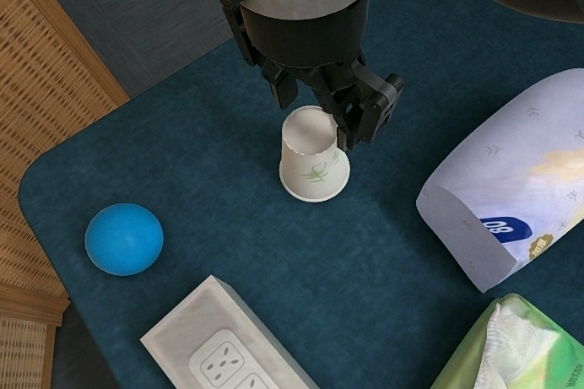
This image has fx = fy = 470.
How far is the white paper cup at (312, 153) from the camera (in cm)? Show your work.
Real span ~ 6.2 cm
Endpoints: (281, 153), (345, 153)
Apparent span = 345 - 281 = 64 px
Distance = focal length * real span / apparent span = 470 * 6.2 / 64 = 45.5 cm
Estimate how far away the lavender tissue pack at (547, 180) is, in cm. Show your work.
Real span ~ 11.5 cm
Endpoints: (493, 114), (580, 221)
Apparent span = sqrt((580 - 493)**2 + (221 - 114)**2) = 138 px
Distance = focal length * real span / apparent span = 470 * 11.5 / 138 = 39.2 cm
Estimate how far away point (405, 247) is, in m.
0.46
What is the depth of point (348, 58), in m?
0.28
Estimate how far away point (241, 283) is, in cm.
45.5
